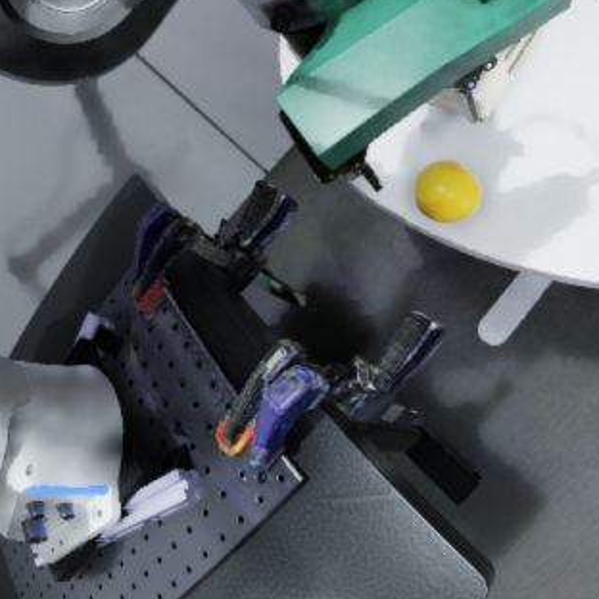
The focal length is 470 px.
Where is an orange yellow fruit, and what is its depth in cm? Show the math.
Position in the image: (455, 194)
Edge pixels: (413, 191), (481, 191)
Apparent size = 481 - 413 = 68 px
Real size ~ 6.1 cm
Distance from the camera = focal length * real size / apparent size = 470 * 6.1 / 68 = 42.2 cm
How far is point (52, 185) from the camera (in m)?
1.06
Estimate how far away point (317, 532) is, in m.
0.30
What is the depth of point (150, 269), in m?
0.41
